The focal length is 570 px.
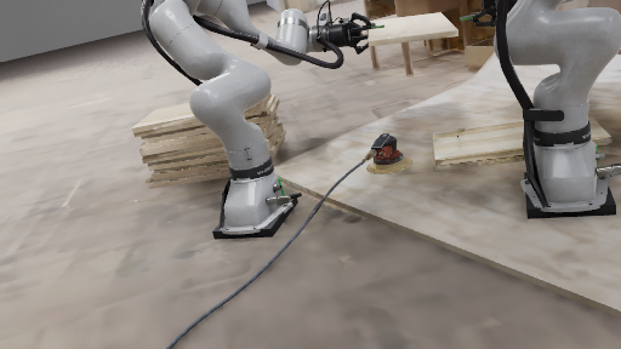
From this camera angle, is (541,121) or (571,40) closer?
(571,40)

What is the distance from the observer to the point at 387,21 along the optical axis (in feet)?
6.342

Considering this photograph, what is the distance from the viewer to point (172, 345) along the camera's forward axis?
1.081m

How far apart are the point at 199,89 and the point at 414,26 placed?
73.1cm

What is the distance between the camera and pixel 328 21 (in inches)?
73.15

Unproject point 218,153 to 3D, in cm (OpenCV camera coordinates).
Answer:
(-31.2, -7.2, 193.1)

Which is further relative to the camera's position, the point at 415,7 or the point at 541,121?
the point at 415,7

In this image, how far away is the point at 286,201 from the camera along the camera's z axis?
147.4 centimetres

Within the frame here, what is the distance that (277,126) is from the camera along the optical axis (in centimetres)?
207.3

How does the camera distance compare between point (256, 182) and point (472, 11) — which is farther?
point (472, 11)

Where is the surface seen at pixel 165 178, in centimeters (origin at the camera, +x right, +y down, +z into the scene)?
(-51.4, 1.5, 201.0)

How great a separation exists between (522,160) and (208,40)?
0.886 meters

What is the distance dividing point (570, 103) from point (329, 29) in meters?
0.860

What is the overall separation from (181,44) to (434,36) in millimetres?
685

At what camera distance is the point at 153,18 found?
4.806 feet

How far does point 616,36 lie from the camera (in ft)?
3.595

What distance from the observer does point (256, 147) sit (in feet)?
4.874
